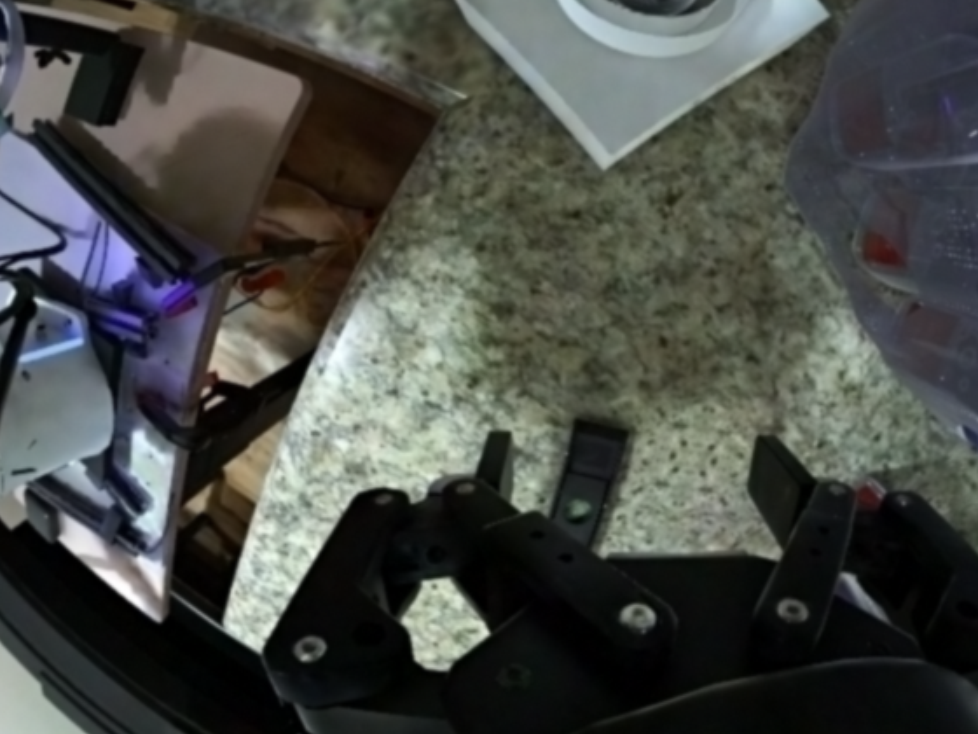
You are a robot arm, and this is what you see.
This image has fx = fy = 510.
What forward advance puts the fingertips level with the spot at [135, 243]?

186 millimetres

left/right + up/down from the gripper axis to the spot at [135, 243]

390 millimetres left, 92 millimetres up

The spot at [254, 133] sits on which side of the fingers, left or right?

Left

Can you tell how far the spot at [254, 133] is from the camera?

331 millimetres

